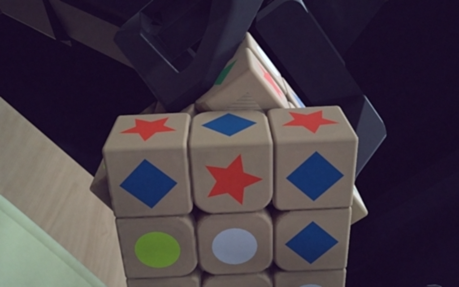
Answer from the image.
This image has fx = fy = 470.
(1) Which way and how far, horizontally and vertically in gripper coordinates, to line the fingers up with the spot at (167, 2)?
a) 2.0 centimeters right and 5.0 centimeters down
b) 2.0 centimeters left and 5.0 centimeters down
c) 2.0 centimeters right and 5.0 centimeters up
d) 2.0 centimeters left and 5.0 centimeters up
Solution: d
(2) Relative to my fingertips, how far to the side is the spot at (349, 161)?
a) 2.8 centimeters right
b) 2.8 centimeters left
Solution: a
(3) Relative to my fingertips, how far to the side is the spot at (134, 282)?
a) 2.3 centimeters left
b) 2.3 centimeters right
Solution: a
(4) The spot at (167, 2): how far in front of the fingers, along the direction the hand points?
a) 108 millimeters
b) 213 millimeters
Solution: a
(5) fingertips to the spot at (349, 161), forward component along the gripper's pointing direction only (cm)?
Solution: 1.4 centimeters
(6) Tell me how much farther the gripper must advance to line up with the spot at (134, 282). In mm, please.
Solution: 15 millimeters
